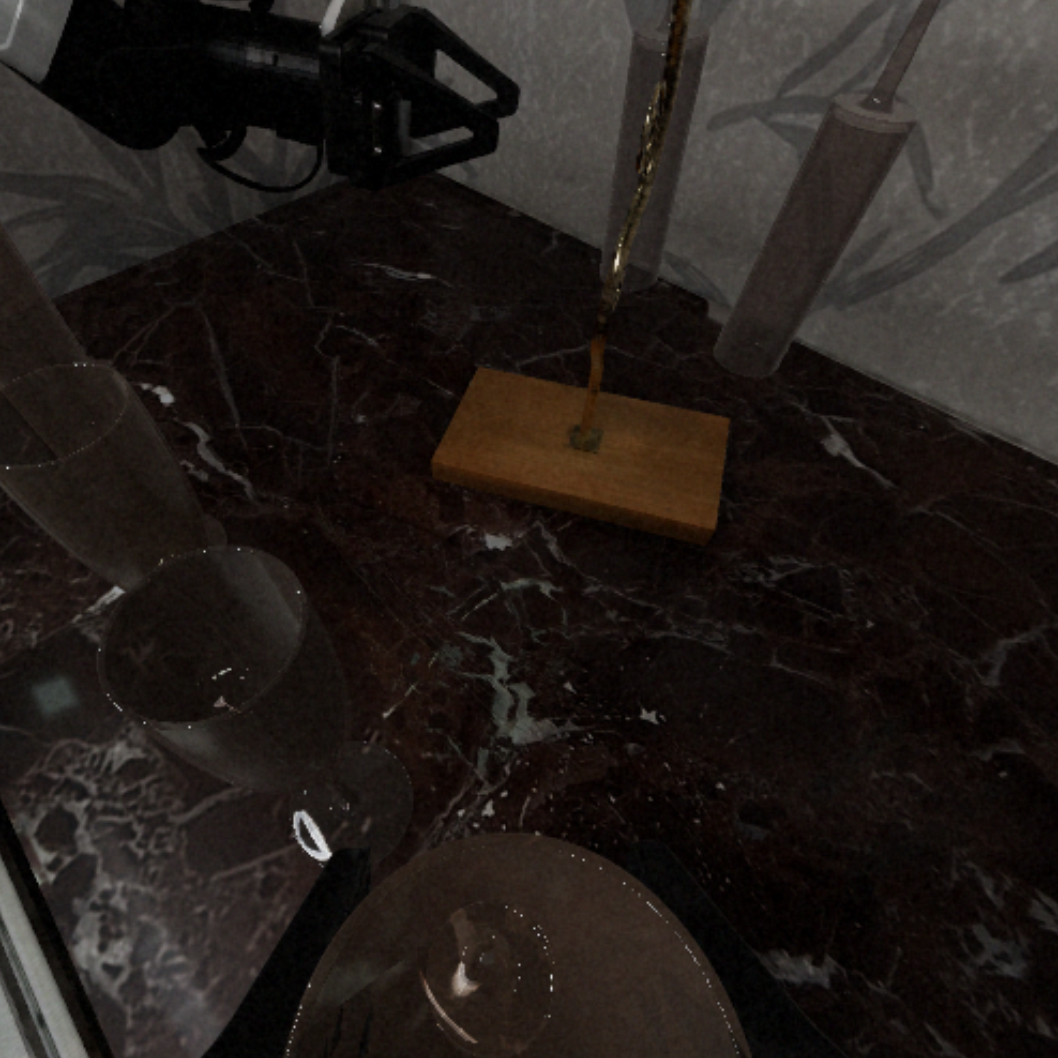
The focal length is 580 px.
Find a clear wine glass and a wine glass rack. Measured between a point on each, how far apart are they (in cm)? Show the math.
Clear wine glass: pixel (832, 185), depth ~ 29.5 cm
Wine glass rack: pixel (590, 463), depth ~ 43.6 cm
Difference in the image plane ~ 15.1 cm
Depth difference = 43.6 - 29.5 = 14.1 cm
Total distance = sqrt(difference in the image plane**2 + depth difference**2) = sqrt(15.1**2 + 14.1**2) = 20.7 cm
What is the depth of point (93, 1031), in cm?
28.7
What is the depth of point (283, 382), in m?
0.528
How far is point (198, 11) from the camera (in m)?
0.344
